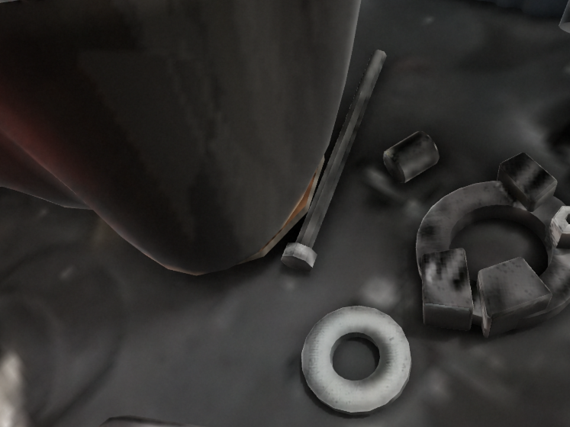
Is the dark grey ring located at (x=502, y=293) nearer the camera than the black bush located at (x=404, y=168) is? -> Yes
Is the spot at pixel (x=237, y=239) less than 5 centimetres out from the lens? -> No
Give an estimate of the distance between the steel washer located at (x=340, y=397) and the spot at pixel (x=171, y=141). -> 7.2 centimetres
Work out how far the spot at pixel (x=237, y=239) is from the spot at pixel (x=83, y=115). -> About 5.2 centimetres.
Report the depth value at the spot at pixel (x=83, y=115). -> 9.7 centimetres or so.
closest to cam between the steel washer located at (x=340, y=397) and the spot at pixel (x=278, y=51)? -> The spot at pixel (x=278, y=51), it seems.
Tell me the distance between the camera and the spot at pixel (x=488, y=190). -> Looks like 14.3 centimetres.
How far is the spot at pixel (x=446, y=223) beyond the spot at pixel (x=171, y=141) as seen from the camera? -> Looks like 3.8 centimetres.
